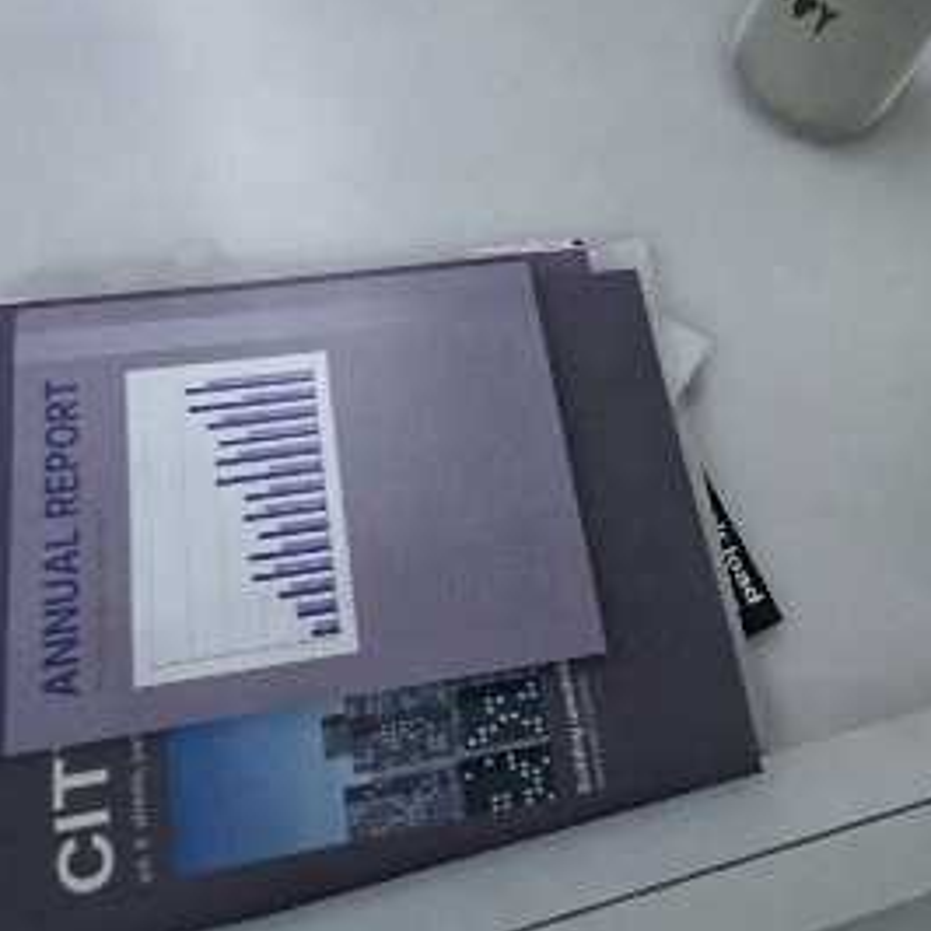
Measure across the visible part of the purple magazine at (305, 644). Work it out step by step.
Real size ≈ 24.5 cm
Edge pixels: (227, 290), (360, 888)
Size in the image = √((360 − 227)² + (888 − 290)²) = 613 px
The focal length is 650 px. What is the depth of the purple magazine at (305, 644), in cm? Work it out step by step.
Depth = focal length × real size / size in the image = 650 × 24.5 / 613 = 26.0 cm
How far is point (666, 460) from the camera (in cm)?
28.7
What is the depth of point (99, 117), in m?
0.341
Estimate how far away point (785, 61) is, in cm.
35.5
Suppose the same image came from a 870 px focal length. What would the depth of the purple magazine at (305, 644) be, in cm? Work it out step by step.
Depth = focal length × real size / size in the image = 870 × 24.5 / 613 = 34.8 cm
